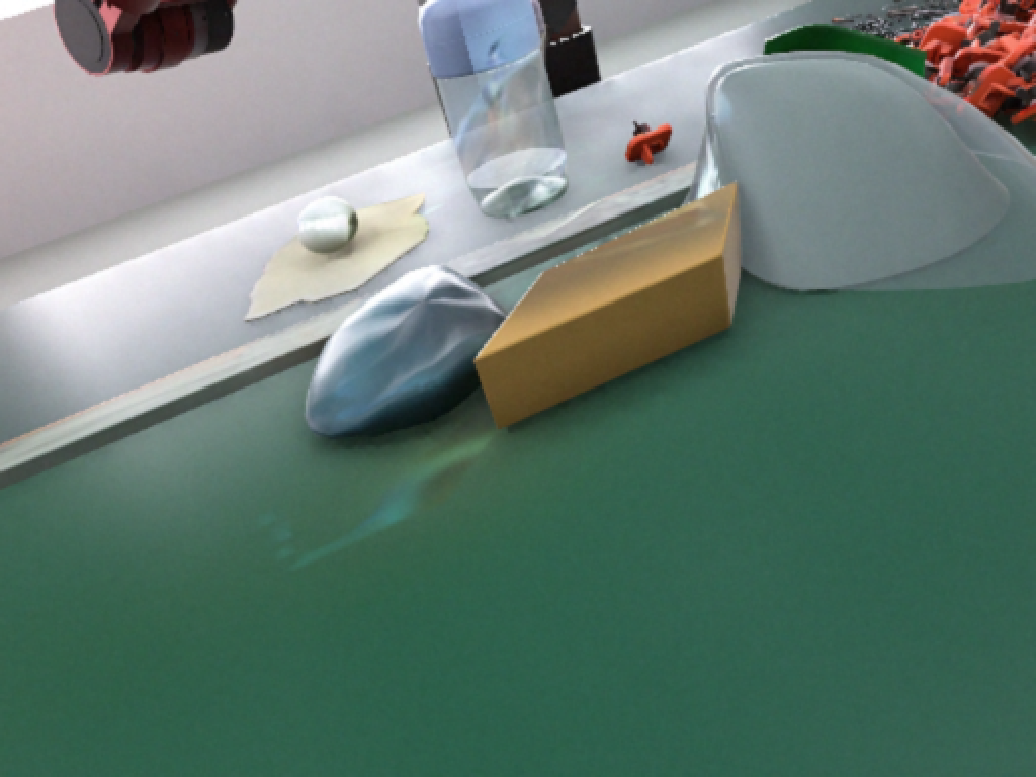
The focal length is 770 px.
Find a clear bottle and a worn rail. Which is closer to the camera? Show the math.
Clear bottle: at (525, 124), depth ≈ 52.7 cm
Worn rail: at (77, 436), depth ≈ 46.3 cm
Comparison: 46.3 < 52.7
Closer to the camera: worn rail
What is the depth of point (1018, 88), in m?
0.480
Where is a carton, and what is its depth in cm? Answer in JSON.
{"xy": [632, 312], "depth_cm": 36.4}
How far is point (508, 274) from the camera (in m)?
0.510
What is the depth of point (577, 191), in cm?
57.7
